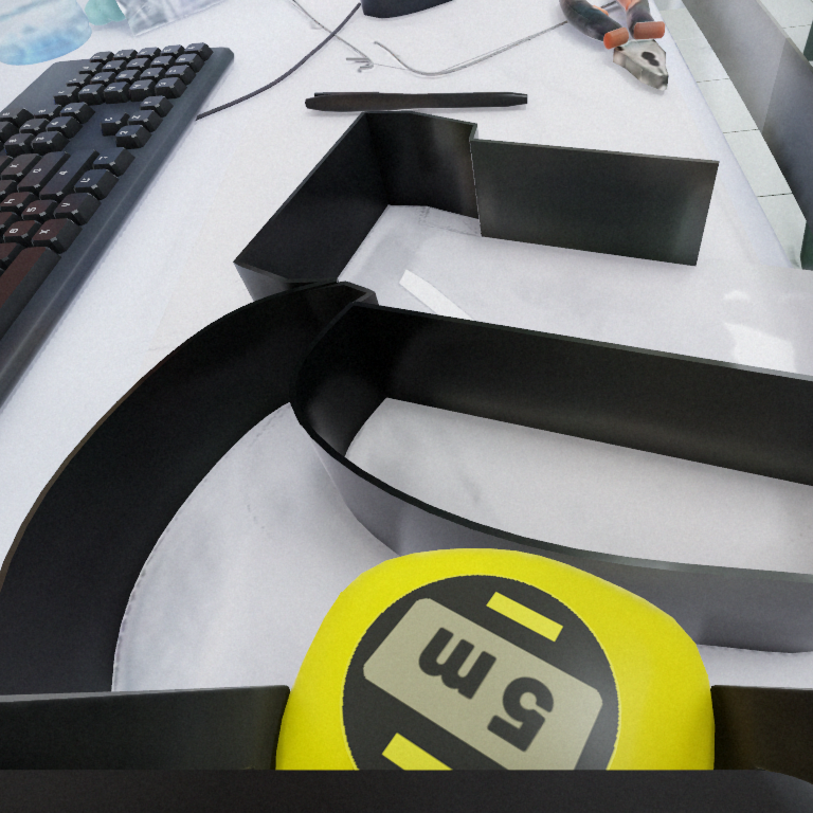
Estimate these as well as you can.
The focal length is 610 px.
<question>To point directly at the pliers @ (582, 15), which way does the arm need to shift in the wrist camera view, upward or downward?</question>
<answer>Camera frame says up.</answer>
<question>Required end-effector translation to the black rod @ (512, 96) in mm?</question>
<answer>I'd say 15 mm to the right, 250 mm up and 257 mm forward.</answer>
<question>To center the gripper on the pliers @ (582, 15), go left or right?</question>
<answer>It's right for the pliers @ (582, 15).</answer>
<question>How far forward must the end effector still travel before its fingertips draw level with the pliers @ (582, 15) in mm?</question>
<answer>It's 298 mm.</answer>
